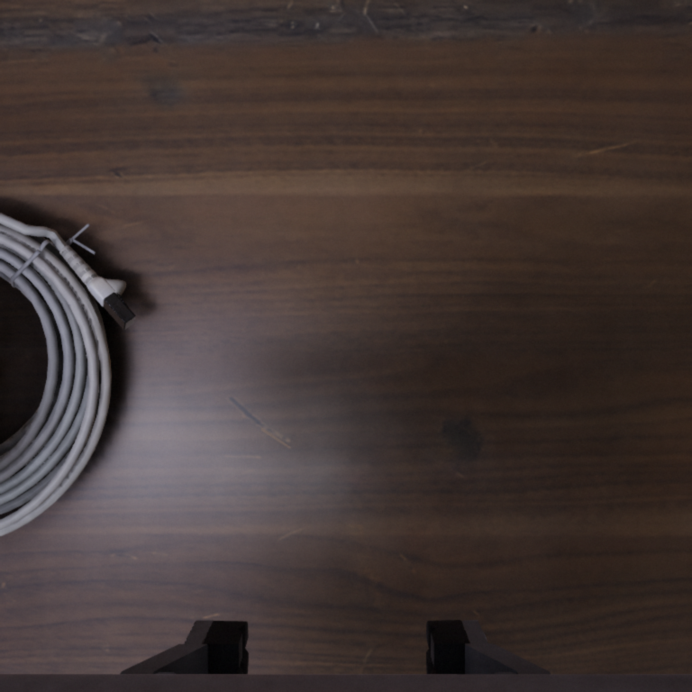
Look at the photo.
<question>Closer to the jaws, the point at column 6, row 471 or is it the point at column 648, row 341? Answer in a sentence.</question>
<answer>For the point at column 6, row 471 versus the point at column 648, row 341, the item nearer the tool tip is the point at column 6, row 471.</answer>
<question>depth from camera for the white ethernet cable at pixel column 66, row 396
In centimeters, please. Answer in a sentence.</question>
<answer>Seen from the camera, the white ethernet cable at pixel column 66, row 396 lies at a depth of 33.0 centimeters.</answer>
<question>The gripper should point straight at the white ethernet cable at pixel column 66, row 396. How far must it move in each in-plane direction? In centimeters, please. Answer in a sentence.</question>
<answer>Along its own axes, the gripper should go toward the white ethernet cable at pixel column 66, row 396 by 13.1 centimeters left and 5.7 centimeters up.</answer>
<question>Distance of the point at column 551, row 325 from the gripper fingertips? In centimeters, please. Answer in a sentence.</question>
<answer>Distance from the claw tips to the point at column 551, row 325 is estimated at 21.0 centimeters.</answer>
